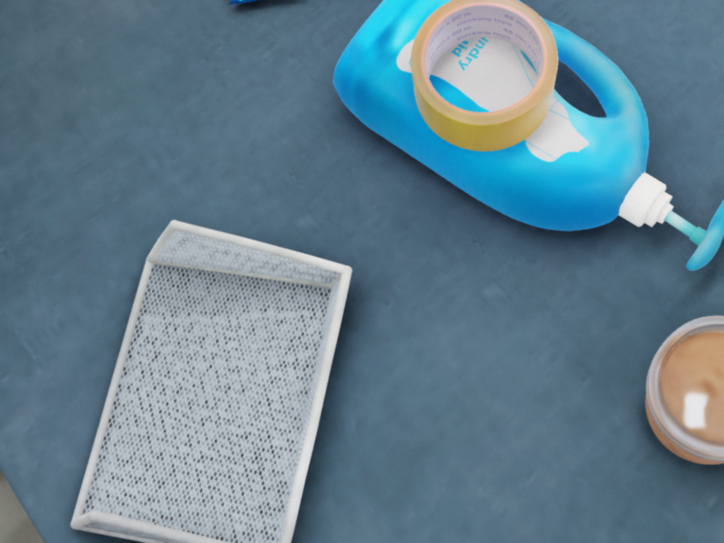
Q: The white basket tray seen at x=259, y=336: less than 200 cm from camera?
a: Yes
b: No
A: a: Yes
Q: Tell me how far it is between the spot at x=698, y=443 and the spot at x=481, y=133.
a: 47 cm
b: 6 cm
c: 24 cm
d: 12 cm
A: c: 24 cm
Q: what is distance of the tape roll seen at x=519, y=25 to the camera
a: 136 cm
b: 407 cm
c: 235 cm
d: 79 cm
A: d: 79 cm
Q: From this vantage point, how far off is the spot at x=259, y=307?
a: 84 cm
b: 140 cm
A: a: 84 cm
